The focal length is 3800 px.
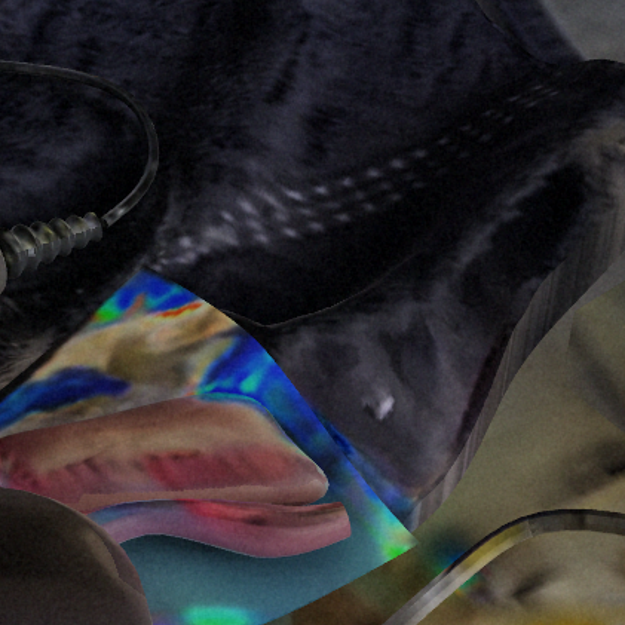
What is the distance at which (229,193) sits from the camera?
0.788 m

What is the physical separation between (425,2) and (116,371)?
14.4 centimetres

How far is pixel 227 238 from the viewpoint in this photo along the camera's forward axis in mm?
782

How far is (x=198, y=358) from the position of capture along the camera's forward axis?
743 millimetres

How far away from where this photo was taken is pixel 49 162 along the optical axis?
79.4cm

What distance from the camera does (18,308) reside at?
2.520 feet

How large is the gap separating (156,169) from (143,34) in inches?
2.12

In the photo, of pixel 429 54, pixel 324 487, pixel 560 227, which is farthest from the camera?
pixel 429 54

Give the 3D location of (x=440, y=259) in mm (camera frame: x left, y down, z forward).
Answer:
(-26, -11, 761)

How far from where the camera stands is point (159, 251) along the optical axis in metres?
0.777

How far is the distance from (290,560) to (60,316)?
0.079 metres

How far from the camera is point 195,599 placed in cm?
71.4

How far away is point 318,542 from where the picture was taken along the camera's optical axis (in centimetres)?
71.6

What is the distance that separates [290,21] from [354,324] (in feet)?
0.342

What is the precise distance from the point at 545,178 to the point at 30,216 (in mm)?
107

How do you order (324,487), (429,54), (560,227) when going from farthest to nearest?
(429,54) → (560,227) → (324,487)

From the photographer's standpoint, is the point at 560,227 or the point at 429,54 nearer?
the point at 560,227

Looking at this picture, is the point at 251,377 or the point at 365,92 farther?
the point at 365,92

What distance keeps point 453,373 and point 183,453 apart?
2.48 inches

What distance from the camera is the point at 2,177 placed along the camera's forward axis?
2.589 feet

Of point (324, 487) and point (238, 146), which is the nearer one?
point (324, 487)

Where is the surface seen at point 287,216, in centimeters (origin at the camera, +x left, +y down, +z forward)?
(0.5, -2.0, 79.0)

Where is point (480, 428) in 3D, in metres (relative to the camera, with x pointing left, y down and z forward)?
(-0.033, 0.023, 0.750)
